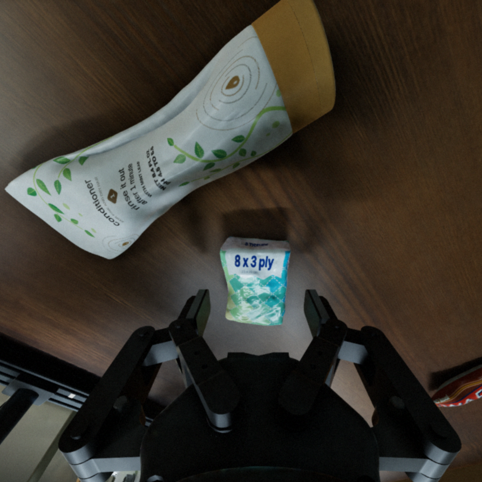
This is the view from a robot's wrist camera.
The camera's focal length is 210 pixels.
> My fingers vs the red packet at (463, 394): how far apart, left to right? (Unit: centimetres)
26.2cm to the right
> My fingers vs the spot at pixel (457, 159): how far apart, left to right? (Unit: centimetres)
13.9cm to the right
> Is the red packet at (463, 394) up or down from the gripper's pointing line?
Down
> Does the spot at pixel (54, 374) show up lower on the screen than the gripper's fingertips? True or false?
True
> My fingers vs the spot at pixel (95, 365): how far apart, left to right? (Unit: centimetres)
20.8cm to the left
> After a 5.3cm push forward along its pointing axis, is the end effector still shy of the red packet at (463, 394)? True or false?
False
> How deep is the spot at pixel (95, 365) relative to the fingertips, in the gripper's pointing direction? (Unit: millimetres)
50mm
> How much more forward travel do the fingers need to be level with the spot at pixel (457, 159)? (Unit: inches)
0.6in
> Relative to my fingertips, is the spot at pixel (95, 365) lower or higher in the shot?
Lower
